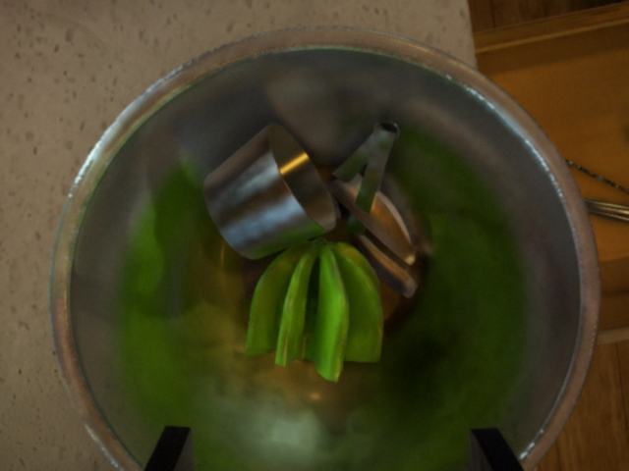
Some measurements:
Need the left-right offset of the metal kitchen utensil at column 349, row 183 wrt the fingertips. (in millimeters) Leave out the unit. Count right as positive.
+11
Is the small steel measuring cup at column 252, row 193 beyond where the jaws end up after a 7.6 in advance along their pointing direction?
No
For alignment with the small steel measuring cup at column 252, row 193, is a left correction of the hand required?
Yes
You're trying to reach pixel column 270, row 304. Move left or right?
left
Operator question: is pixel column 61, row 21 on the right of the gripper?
No
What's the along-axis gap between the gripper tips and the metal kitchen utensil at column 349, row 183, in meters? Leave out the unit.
0.127
